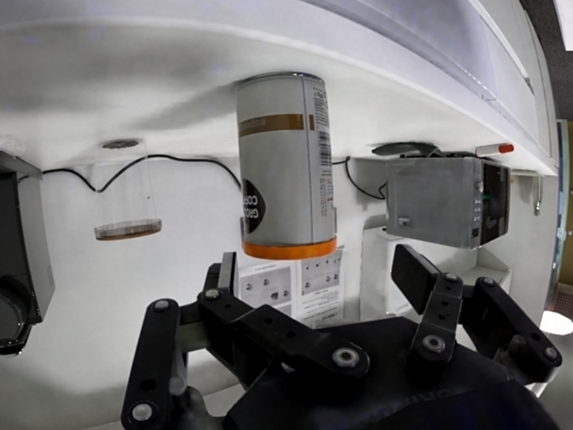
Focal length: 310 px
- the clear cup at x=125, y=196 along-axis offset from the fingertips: 21.9 cm
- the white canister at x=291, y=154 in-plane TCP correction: 0.8 cm left and 4.9 cm up
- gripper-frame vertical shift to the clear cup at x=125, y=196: 1.8 cm down
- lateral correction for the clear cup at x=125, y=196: 19.7 cm left
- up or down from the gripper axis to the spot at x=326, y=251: Down
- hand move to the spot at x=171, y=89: 9.5 cm left, 9.8 cm up and 8.6 cm forward
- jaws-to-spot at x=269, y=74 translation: 2.2 cm left, 10.5 cm up and 6.6 cm forward
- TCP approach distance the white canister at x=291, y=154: 5.2 cm
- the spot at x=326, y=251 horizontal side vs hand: Right
